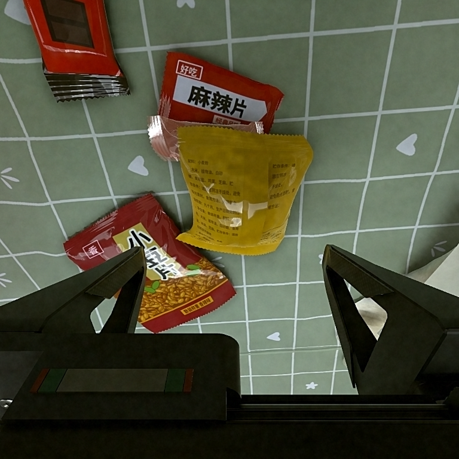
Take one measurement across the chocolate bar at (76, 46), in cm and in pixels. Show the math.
True size ~ 4.2 cm
Edges: (41, 57), (111, 37)
Apparent size = sqrt((111 - 41)**2 + (57 - 37)**2) = 73 px
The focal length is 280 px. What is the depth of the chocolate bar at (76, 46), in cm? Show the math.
Distance = focal length * true size / apparent size = 280 * 4.2 / 73 = 16.1 cm
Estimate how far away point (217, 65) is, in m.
0.177
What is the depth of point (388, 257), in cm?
25.0
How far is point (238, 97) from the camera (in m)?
0.182
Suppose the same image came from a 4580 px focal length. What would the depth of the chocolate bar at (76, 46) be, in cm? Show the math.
Distance = focal length * true size / apparent size = 4580 * 4.2 / 73 = 263.5 cm
